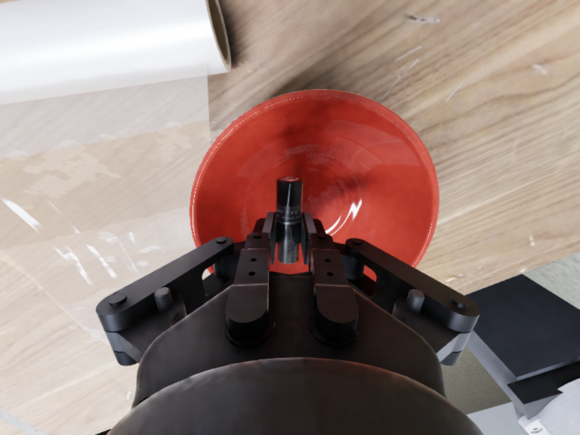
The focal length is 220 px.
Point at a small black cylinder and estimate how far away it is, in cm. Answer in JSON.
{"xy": [291, 193], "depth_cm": 13.8}
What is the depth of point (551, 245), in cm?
21.9
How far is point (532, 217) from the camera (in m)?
0.206
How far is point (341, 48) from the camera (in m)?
0.151
